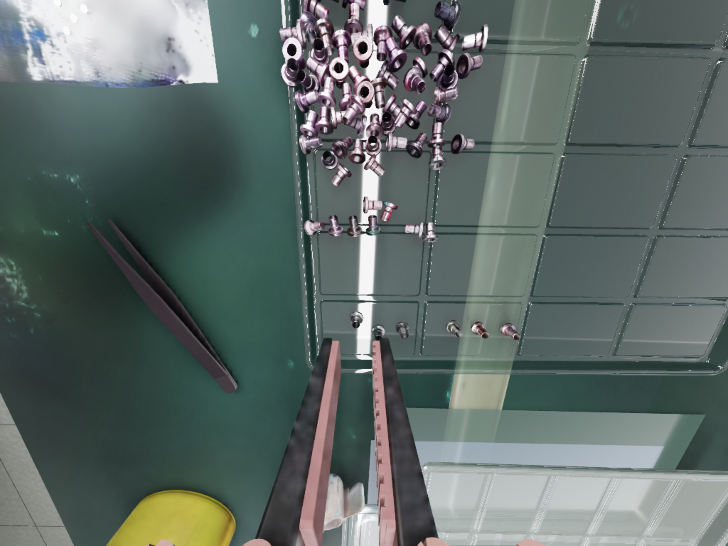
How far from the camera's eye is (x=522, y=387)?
0.169 m

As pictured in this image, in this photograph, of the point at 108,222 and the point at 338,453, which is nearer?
the point at 108,222

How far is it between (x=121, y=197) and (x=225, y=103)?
85 mm

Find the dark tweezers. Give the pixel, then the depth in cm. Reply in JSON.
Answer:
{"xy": [174, 322], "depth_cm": 14.0}

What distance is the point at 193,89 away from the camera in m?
0.116

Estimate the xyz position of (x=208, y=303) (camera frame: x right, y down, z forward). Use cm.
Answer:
(-10.7, 2.1, 14.8)

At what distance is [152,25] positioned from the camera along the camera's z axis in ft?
0.358

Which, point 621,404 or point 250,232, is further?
point 621,404

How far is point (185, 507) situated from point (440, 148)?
0.337 meters

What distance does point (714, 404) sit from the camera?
17.4cm

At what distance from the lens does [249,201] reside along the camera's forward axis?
13.1cm

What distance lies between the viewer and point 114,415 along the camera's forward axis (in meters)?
0.172

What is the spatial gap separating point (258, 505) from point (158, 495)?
87 millimetres

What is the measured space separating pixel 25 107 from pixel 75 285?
0.102 meters

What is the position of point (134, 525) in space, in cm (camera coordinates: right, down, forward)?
(-18.3, 20.2, 17.2)

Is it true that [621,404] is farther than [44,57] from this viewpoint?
Yes

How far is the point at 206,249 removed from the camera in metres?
0.139

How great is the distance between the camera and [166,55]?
0.369 ft
